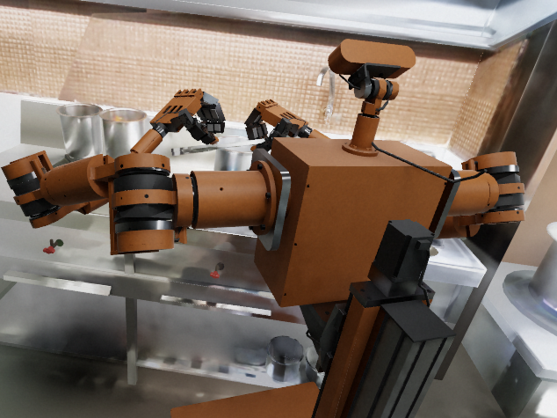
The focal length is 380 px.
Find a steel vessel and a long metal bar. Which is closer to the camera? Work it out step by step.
Steel vessel: pixel (276, 364), depth ≈ 164.6 cm
Long metal bar: pixel (228, 308), depth ≈ 146.8 cm
Comparison: 146.8 < 164.6
Answer: long metal bar
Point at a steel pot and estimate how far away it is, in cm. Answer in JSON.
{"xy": [78, 118], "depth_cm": 166.5}
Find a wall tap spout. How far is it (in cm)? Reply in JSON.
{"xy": [320, 77], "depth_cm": 157.8}
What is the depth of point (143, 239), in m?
0.59
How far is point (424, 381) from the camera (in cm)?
61.1
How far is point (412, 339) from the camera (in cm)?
54.8
